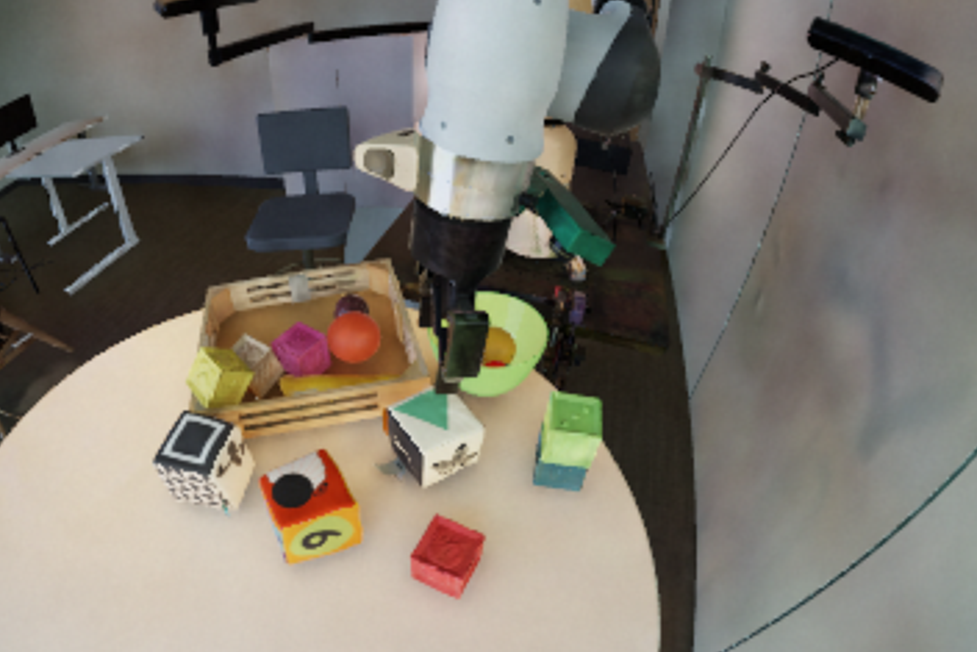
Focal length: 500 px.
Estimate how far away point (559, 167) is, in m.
0.799
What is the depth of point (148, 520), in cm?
50.1
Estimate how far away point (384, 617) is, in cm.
43.9
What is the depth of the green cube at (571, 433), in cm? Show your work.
Physical size ≈ 7.3 cm
Edges: (567, 465), (577, 397)
Size in the image = √((577 − 567)² + (465 − 397)²) = 69 px
Distance from the camera = focal length × physical size / size in the image = 500 × 7.3 / 69 = 52.9 cm
